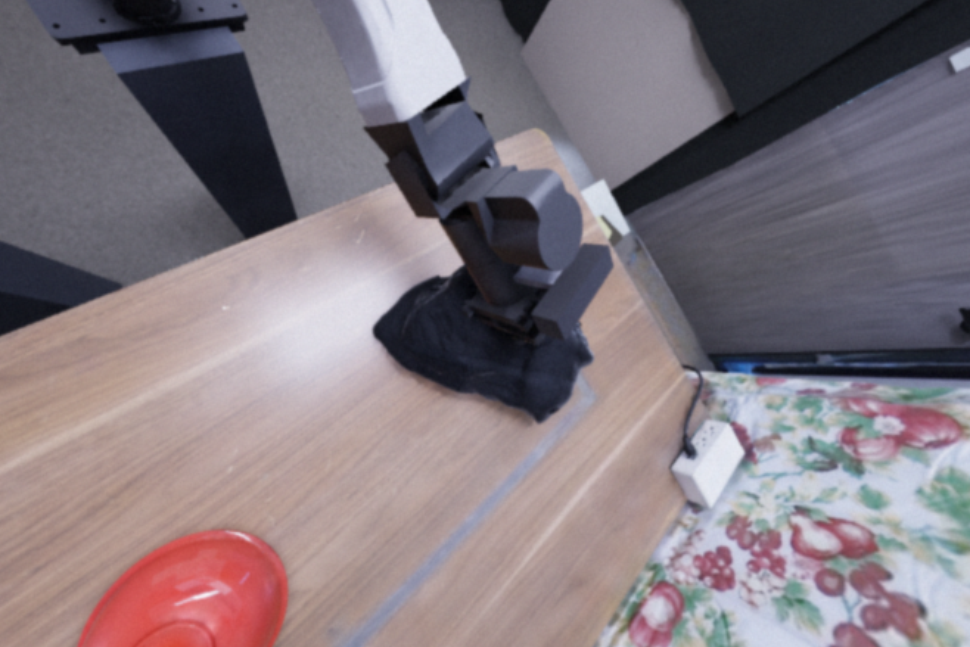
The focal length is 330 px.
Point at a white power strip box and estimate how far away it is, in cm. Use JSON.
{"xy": [706, 469], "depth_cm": 57.3}
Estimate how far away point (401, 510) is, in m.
0.417
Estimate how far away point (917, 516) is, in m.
0.430
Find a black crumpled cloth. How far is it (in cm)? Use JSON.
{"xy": [538, 379], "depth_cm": 39.9}
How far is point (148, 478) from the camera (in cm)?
33.2
